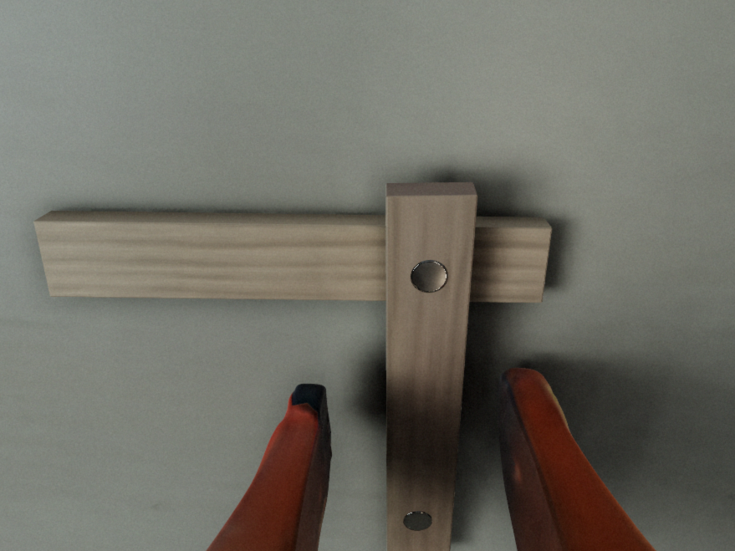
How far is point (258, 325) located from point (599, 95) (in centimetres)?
9.1

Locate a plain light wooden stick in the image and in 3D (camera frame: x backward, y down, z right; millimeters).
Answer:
(351, 258), at (-127, -4, -3)

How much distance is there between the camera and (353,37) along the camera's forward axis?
11.6 cm

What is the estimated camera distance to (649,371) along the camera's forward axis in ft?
0.477

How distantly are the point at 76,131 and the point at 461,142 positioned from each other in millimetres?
80

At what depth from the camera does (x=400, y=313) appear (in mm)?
124

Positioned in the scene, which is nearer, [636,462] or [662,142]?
[662,142]

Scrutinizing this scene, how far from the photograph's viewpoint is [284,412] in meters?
0.153

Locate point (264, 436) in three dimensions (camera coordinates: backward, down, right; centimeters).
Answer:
(-15.7, 4.2, -2.7)

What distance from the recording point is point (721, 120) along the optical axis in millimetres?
120

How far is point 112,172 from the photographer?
12.9 centimetres

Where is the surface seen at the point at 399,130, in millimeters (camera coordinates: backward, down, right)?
(-123, -30, 7)

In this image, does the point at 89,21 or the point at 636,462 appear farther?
the point at 636,462

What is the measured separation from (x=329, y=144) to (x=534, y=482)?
0.079 metres

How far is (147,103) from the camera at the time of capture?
123mm

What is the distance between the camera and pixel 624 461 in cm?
15.7

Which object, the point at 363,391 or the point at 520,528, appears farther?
the point at 363,391

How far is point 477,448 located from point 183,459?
7.8 centimetres
